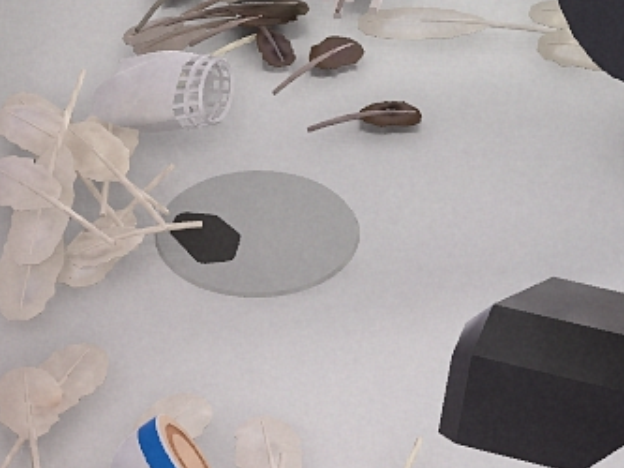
[INFO] the white plastic skirt @ [145, 105] depth from viewpoint: 88 cm
[INFO] the surface at [338, 103] distance from lens: 90 cm
[INFO] measured depth of the surface at [606, 87]: 91 cm
[INFO] depth reading for the surface at [165, 263]: 84 cm
[INFO] which nearer the surface at [291, 465] or the surface at [270, 77]: the surface at [291, 465]
[INFO] camera depth of the surface at [45, 160]: 86 cm
